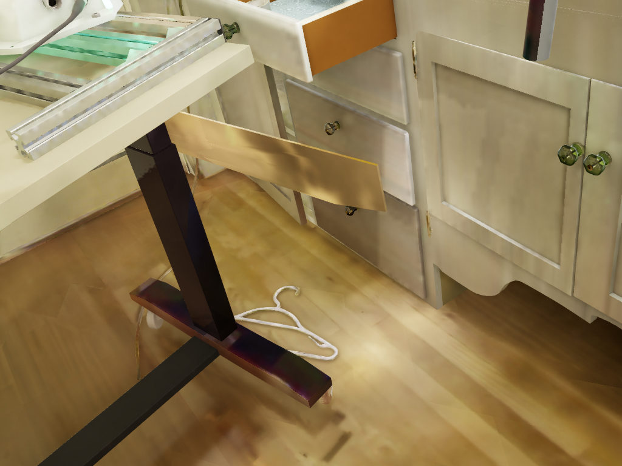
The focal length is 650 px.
Prompt: Estimate, in the real 3D scene, the distance from the sink cabinet door at <483, 167> to the white hanger at <303, 329>.
Response: Straight line: 0.65 m.

Prompt: Can you tell how far the white hanger at <303, 329> is from the camera?
Response: 1.63 m, roughly.

Prompt: What is the distance between the camera and the sink cabinet door at <483, 167>?
Response: The sink cabinet door at <483, 167> sits about 1.21 m away.

Prompt: Let me know the depth of the spot at pixel <224, 267>.
Response: It's 1.90 m away.

Prompt: Find the distance between the spot at pixel <446, 461> and the camera.
Response: It's about 1.28 m away.

